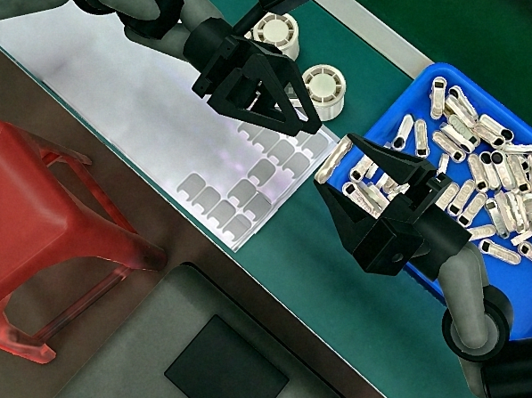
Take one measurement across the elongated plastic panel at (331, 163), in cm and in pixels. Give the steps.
True size ~ 5.1 cm
Opposite edges: (318, 181), (349, 139)
Size in the image = sqrt((349 - 318)**2 + (181 - 139)**2) = 52 px
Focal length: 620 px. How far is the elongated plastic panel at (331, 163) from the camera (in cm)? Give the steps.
Distance from the camera = focal length * true size / size in the image = 620 * 5.1 / 52 = 60.8 cm
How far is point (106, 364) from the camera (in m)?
1.211
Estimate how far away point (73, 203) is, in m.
1.075
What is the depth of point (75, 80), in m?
0.829
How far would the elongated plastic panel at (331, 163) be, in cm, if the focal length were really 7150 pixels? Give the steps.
Distance from the camera = focal length * true size / size in the image = 7150 * 5.1 / 52 = 701.2 cm
